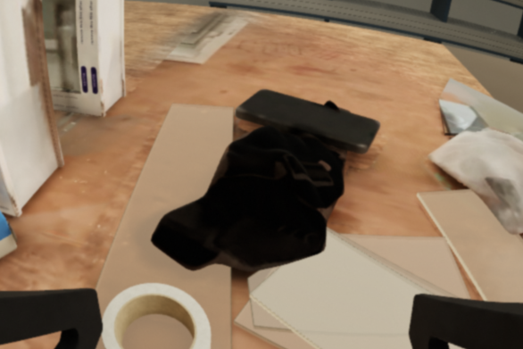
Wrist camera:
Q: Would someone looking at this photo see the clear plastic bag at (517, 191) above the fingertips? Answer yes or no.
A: Yes.
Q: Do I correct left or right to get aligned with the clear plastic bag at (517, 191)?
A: right
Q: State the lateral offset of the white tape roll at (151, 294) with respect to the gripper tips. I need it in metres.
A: Approximately 0.063 metres to the left.
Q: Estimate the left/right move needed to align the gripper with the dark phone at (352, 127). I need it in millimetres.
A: 84 millimetres to the right to line up with the dark phone at (352, 127).
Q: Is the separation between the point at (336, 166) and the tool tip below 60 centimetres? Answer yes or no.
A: yes
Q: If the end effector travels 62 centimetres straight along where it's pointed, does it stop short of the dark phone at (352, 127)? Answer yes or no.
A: no
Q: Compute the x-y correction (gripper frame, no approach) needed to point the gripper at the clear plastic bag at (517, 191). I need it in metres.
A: The alignment correction needed for the clear plastic bag at (517, 191) in the tool frame is 0.237 metres to the right and 0.018 metres down.
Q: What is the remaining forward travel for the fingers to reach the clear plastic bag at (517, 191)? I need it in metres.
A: About 0.217 metres along the axis.
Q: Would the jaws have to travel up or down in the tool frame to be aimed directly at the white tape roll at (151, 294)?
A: To aim directly at the white tape roll at (151, 294), the end effector must shift, in its own frame, down.
